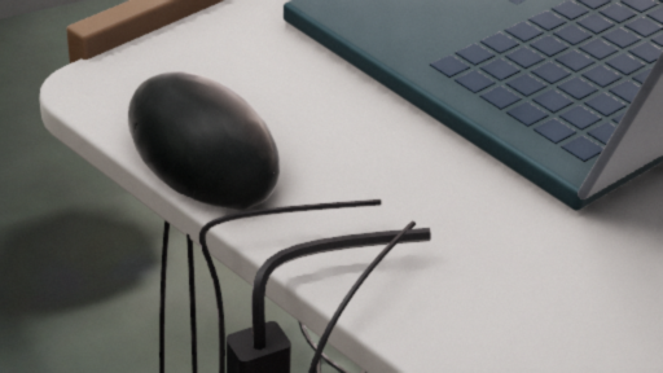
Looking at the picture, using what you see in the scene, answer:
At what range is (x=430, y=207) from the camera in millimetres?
654

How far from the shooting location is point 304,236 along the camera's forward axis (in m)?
0.635

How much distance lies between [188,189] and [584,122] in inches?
7.64

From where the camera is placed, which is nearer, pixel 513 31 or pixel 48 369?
pixel 513 31

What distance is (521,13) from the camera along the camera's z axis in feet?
2.527

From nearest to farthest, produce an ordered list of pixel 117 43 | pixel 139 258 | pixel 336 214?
1. pixel 336 214
2. pixel 117 43
3. pixel 139 258

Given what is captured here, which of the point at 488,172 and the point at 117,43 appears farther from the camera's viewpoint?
the point at 117,43

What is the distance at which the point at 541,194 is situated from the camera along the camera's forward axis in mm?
664

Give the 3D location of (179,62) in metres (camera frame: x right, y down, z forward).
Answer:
(-0.079, -0.064, 0.744)

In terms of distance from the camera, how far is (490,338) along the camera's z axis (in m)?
0.587

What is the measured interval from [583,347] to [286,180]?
0.164m

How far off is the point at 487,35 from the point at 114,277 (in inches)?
36.72

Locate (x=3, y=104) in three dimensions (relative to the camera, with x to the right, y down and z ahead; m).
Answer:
(-0.429, -0.108, 1.869)

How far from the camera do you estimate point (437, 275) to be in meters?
0.617

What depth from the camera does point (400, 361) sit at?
574 millimetres

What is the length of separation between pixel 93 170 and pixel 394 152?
1123mm

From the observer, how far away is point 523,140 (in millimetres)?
677
